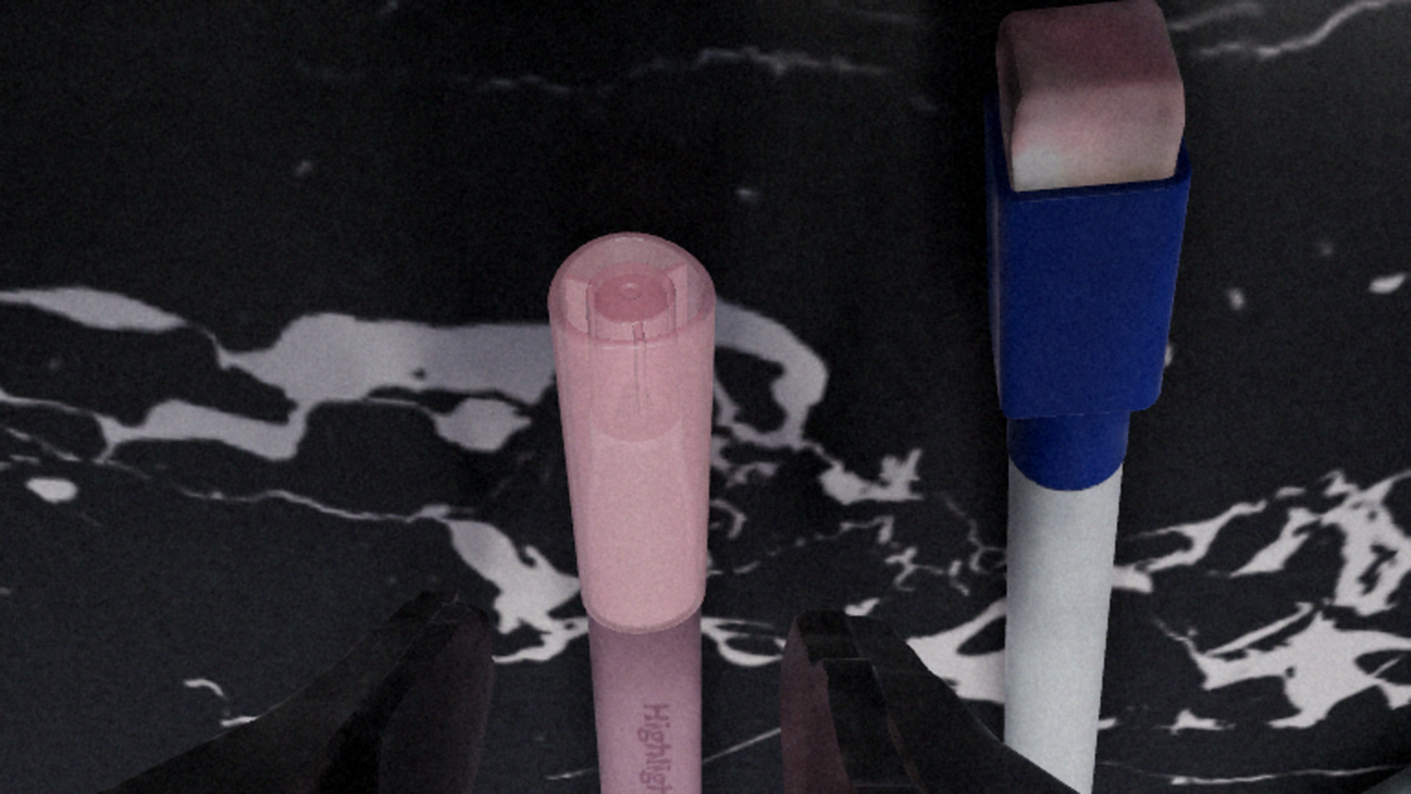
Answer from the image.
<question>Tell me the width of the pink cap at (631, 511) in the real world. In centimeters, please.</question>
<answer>About 1.2 centimeters across.</answer>
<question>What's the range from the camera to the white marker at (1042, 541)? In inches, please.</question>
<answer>Its depth is about 5.3 inches.</answer>
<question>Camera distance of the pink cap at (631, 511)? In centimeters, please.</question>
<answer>12.8 centimeters.</answer>
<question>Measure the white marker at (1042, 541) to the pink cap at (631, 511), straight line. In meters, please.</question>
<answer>approx 0.036 meters</answer>
